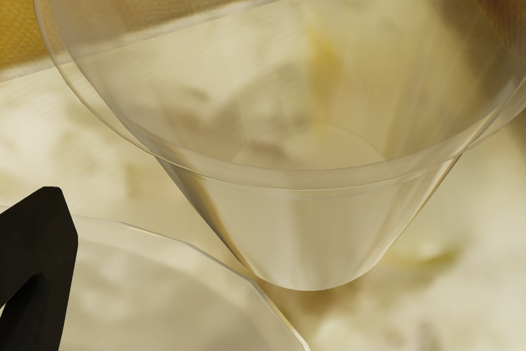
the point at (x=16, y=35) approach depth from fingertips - 121 millimetres
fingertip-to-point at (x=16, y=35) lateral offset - 112 millimetres left
